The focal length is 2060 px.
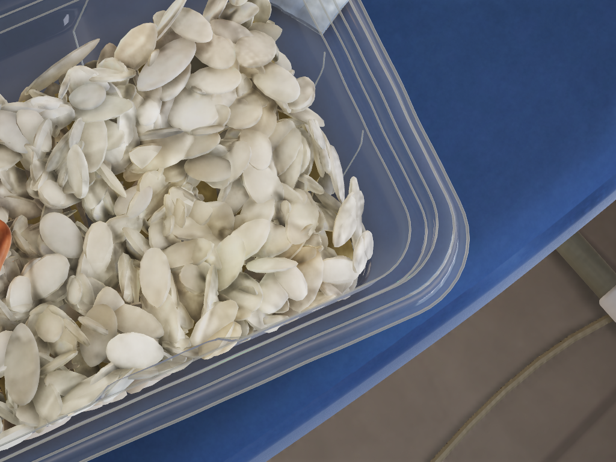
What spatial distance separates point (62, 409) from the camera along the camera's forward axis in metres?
0.584

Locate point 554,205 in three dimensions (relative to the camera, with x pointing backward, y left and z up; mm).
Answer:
(-649, -78, 8)

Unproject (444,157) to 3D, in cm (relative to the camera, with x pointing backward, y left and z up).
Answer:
(-64.8, -4.3, 2.3)

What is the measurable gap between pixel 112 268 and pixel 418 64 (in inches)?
4.83

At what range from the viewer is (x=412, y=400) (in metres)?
1.550

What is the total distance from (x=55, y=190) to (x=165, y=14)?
0.208 feet

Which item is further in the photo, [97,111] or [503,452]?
[503,452]

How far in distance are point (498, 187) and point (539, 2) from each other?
64 millimetres

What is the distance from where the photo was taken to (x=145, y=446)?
2.041ft

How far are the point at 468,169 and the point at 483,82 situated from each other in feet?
0.096

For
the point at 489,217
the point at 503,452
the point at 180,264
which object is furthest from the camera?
the point at 503,452

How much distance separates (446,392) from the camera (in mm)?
1553

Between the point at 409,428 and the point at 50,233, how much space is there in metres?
0.972

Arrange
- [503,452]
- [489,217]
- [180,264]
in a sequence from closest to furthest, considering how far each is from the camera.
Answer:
[180,264] → [489,217] → [503,452]

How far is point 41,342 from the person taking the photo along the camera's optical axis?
59.6cm

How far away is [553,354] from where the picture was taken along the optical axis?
5.109 ft

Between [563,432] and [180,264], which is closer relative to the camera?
[180,264]

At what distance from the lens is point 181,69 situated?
606 millimetres

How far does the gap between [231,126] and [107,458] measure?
107 mm

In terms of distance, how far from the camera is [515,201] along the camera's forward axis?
2.119ft

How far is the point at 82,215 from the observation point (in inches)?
24.18

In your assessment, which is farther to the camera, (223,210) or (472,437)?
(472,437)

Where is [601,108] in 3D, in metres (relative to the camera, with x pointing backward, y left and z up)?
(-0.654, -0.093, 0.039)
